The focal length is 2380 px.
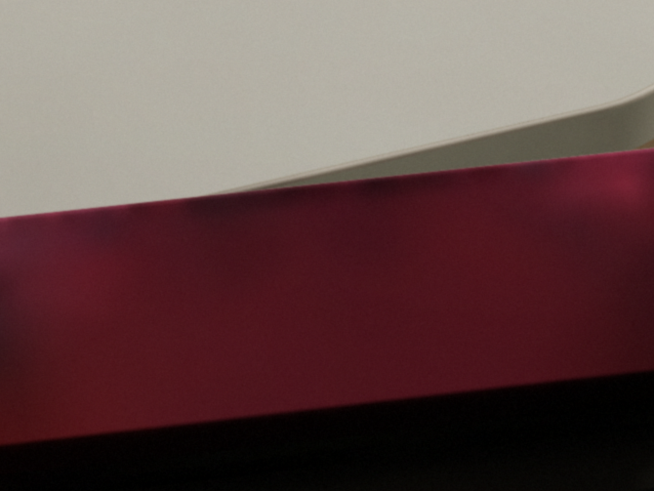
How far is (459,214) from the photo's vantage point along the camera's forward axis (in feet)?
1.377

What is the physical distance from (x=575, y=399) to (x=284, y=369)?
5.2 centimetres

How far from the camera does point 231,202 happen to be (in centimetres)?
41.8

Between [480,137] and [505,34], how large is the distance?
0.055 metres

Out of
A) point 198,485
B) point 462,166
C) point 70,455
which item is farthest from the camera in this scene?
point 462,166

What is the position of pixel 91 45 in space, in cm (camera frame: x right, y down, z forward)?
(-8.0, -6.8, 80.9)

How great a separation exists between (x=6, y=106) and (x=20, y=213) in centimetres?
5.4

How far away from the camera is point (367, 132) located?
77.0 cm

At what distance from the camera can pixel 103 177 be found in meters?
0.757

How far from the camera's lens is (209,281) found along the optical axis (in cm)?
41.2

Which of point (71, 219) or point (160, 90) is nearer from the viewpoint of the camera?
point (71, 219)

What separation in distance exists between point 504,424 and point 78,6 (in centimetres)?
43.6

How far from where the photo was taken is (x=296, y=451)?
419 millimetres

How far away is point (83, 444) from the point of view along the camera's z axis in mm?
400

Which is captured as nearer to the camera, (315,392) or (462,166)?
(315,392)

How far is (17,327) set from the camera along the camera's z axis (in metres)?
0.407

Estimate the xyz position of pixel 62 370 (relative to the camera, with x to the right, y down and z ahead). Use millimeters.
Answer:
(-45, 21, 404)
